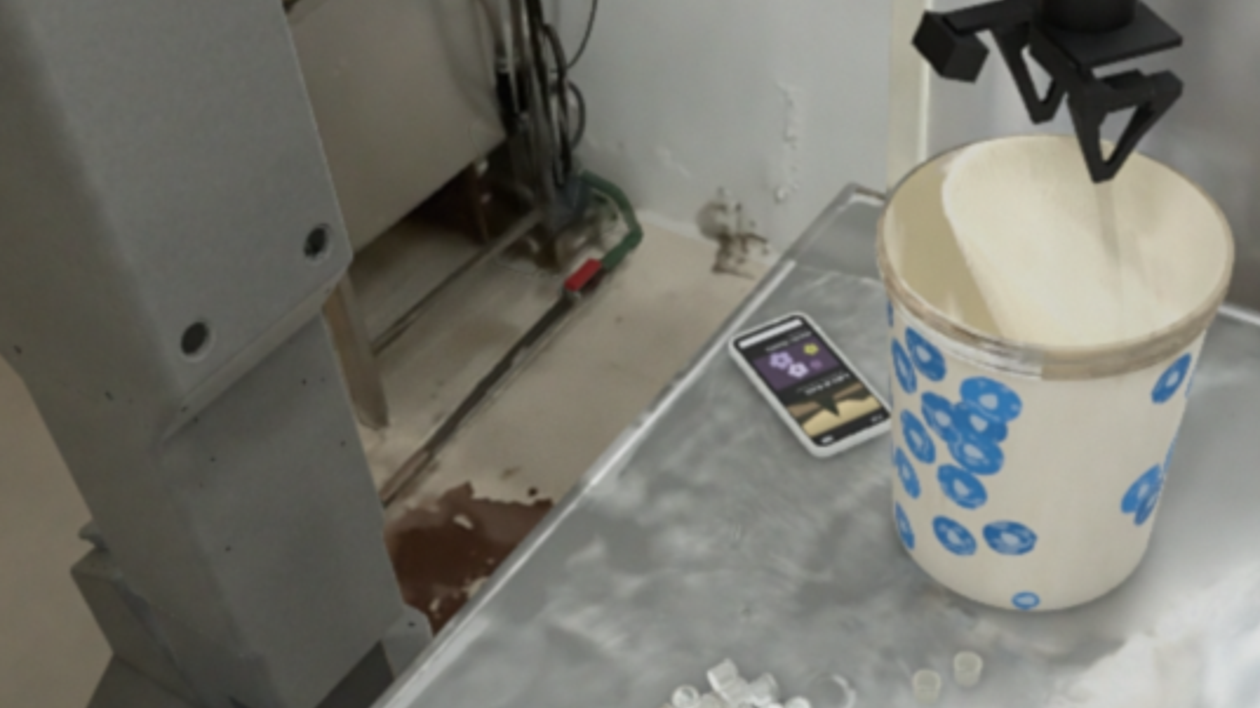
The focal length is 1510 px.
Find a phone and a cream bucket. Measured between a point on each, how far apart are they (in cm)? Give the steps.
Phone: pixel (788, 363), depth: about 130.8 cm
Cream bucket: pixel (995, 302), depth: about 116.8 cm
Difference across the image: about 16.1 cm
Depth difference = 130.8 - 116.8 = 14.0 cm
Distance = sqrt(difference across the image^2 + depth difference^2) = sqrt(16.1^2 + 14.0^2) = 21.3 cm
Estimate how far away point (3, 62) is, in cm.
87.5
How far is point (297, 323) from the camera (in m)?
1.18
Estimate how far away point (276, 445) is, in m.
1.24
